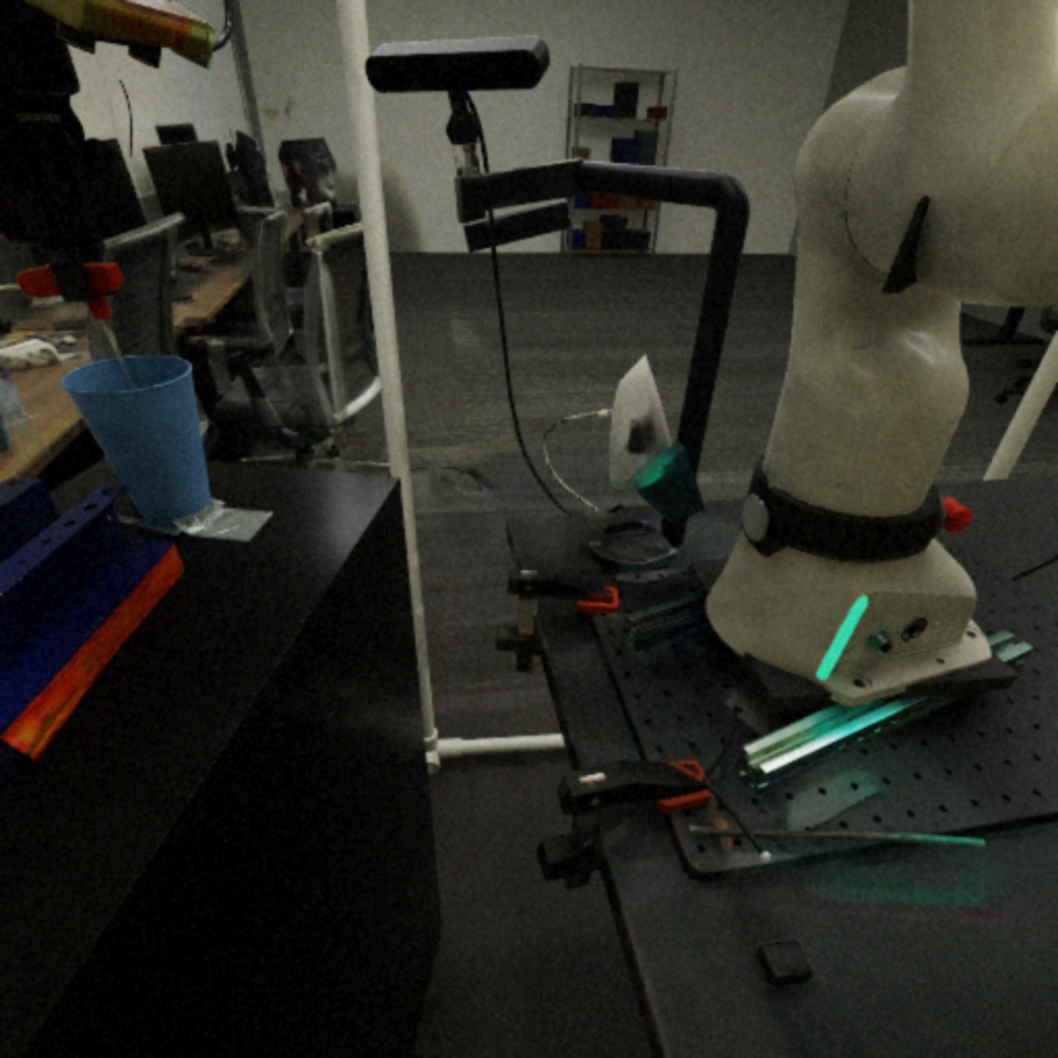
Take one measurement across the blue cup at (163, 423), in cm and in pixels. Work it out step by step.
Physical span ≈ 7.9 cm
Endpoints: (107, 458), (195, 404)
Span in pixels = √((195 − 107)² + (458 − 404)²) = 103 px
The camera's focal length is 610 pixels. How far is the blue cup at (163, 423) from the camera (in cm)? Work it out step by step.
Distance = focal length × physical span ÷ span in pixels = 610 × 7.9 ÷ 103 = 46.8 cm
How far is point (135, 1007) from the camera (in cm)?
29.7
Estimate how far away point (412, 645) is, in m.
0.746
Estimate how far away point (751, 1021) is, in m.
0.329
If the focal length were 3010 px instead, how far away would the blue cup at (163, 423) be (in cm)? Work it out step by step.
Distance = focal length × physical span ÷ span in pixels = 3010 × 7.9 ÷ 103 = 230.9 cm
